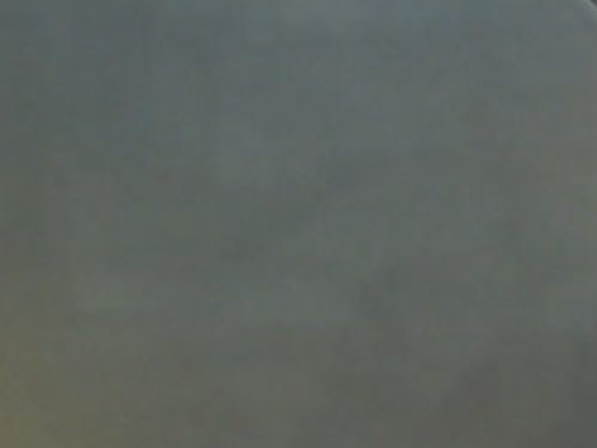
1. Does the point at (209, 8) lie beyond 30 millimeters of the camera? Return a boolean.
True
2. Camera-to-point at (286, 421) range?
About 75 millimeters
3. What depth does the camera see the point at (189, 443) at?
About 75 millimeters
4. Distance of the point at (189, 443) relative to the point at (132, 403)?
About 5 millimeters
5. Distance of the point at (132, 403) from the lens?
About 74 millimeters
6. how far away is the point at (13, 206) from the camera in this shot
About 71 millimeters
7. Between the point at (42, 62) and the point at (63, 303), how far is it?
About 16 millimeters
